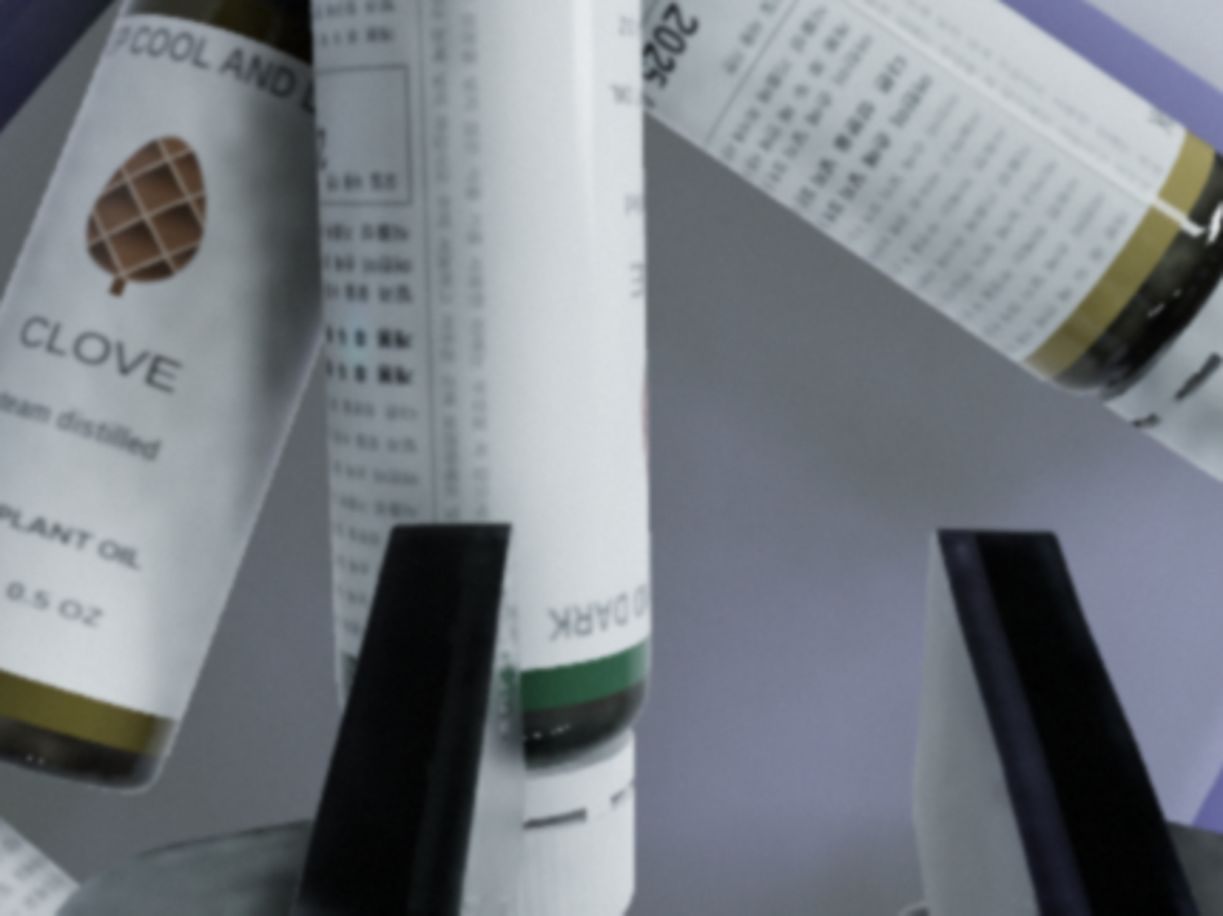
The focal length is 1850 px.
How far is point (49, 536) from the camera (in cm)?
13.1
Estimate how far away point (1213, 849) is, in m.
0.088
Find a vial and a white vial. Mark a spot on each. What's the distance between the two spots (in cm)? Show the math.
Vial: at (140, 527), depth ≈ 13.4 cm
White vial: at (1016, 137), depth ≈ 14.5 cm
Offset in the image plane ≈ 7.2 cm
Depth offset = 14.5 − 13.4 = 1.1 cm
Distance = √(offset in the image plane² + depth offset²) = √(7.2² + 1.1²) = 7.3 cm
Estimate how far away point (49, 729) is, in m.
0.130
